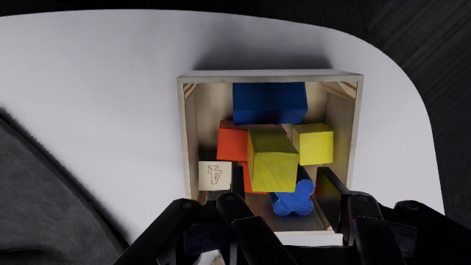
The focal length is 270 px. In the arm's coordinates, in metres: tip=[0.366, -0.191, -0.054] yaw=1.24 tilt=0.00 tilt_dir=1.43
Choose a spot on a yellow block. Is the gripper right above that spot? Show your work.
Yellow block: at (268, 165)
Where the gripper would land: (276, 173)
Offset right in the image ≈ -0.006 m
Offset up in the image ≈ 0.005 m
Image right, in the arm's axes = (cos(yaw), sin(yaw)) = (cos(1.24), sin(1.24)) = (0.325, 0.946)
Image up, in the arm's axes = (-sin(yaw), cos(yaw)) = (-0.946, 0.325)
Move = offset right × image right + offset up × image up = -0.006 × (0.325, 0.946) + 0.005 × (-0.946, 0.325) = (-0.007, -0.004) m
Goal = tip + move = (0.366, -0.191) + (-0.007, -0.004) = (0.359, -0.195) m
Length of the move = √((-0.007)² + (-0.004)²) = 0.008 m
Lined up (within 0.02 m)? 0.008 < 0.02, so yes
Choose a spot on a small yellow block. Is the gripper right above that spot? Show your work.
Small yellow block: at (318, 152)
Where the gripper would land: (276, 173)
Offset right in the image ≈ 0.047 m
Offset up in the image ≈ -0.006 m (measured in the arm's xy plane; from this camera angle, the point appears above the landing spot)
Image right, in the arm's axes = (cos(yaw), sin(yaw)) = (cos(1.24), sin(1.24)) = (0.325, 0.946)
Image up, in the arm's axes = (-sin(yaw), cos(yaw)) = (-0.946, 0.325)
Move = offset right × image right + offset up × image up = 0.047 × (0.325, 0.946) + (-0.006) × (-0.946, 0.325) = (0.021, 0.043) m
Goal = tip + move = (0.366, -0.191) + (0.021, 0.043) = (0.387, -0.148) m
Length of the move = √(0.021² + 0.043²) = 0.048 m
Lined up (within 0.02 m)? 0.048 ≥ 0.02, so no
